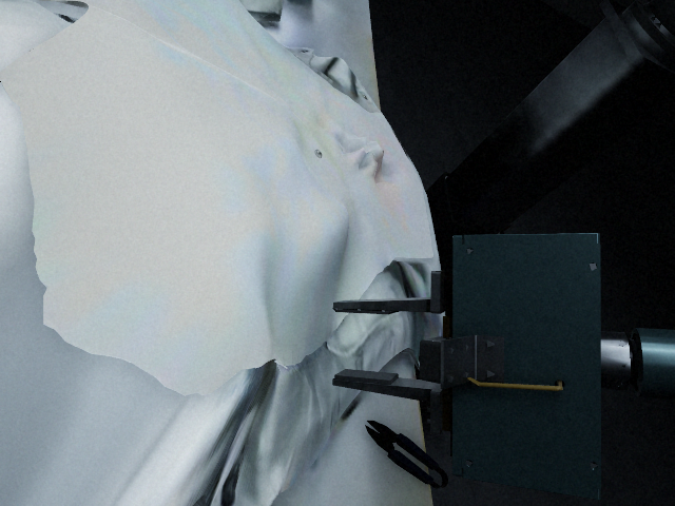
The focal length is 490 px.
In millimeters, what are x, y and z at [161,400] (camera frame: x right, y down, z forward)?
(-106, 89, 298)

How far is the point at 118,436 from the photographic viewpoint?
0.290 m

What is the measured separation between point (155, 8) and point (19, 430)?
446mm

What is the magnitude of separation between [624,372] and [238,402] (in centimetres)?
22.5

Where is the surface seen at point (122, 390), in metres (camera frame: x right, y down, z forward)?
(-0.129, 0.083, 0.297)

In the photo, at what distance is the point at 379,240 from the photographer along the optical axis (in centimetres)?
58.5

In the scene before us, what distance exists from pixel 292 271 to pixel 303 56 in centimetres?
49.8

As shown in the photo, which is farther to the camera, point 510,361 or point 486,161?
point 486,161

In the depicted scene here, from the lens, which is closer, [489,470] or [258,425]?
[489,470]

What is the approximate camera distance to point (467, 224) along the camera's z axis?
100.7 cm

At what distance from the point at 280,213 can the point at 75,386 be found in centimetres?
18.4

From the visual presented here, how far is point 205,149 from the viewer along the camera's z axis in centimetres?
36.4

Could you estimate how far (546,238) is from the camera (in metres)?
0.290

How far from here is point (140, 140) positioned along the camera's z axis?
340 mm

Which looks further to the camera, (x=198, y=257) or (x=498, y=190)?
(x=498, y=190)

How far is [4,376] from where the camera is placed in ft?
0.961

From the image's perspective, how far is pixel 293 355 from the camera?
0.403 meters
